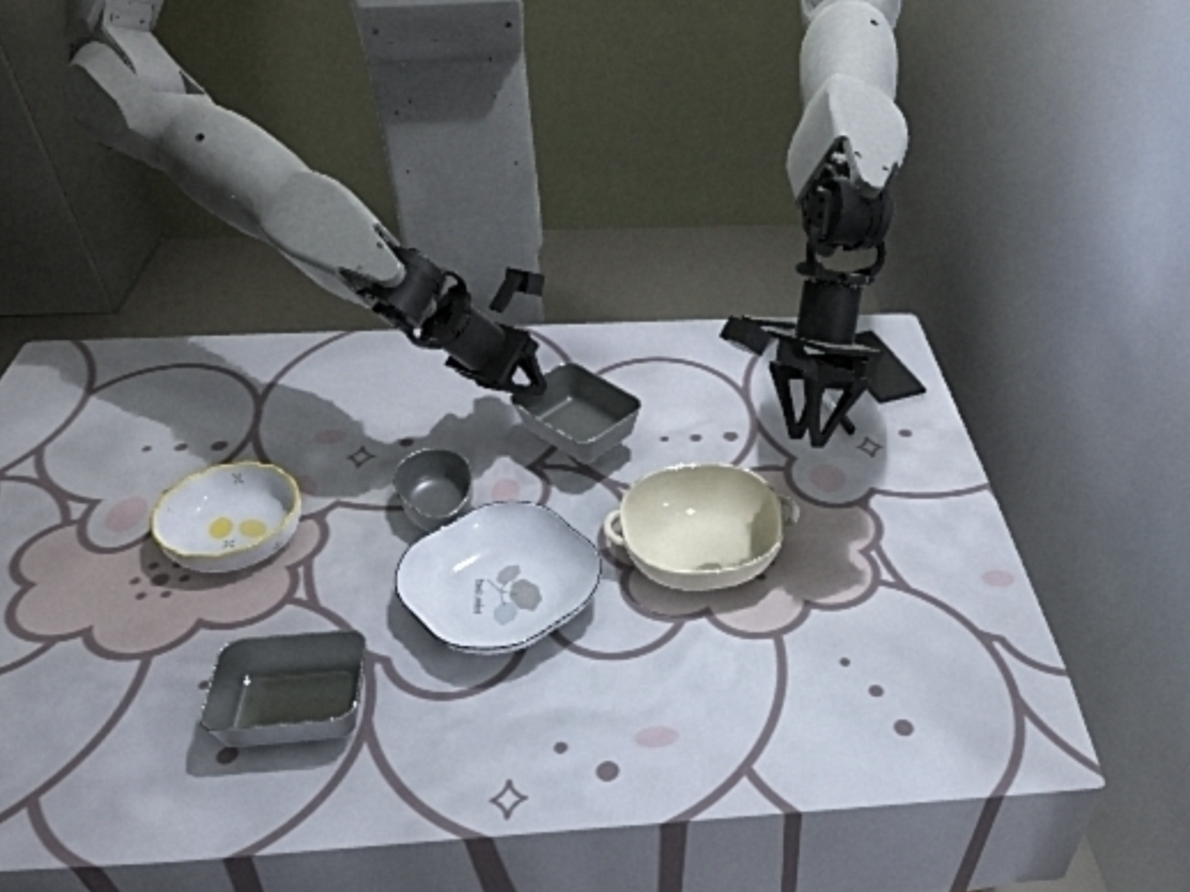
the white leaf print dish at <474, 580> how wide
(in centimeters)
18.5 centimetres.

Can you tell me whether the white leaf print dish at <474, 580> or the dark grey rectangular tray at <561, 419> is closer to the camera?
The white leaf print dish.

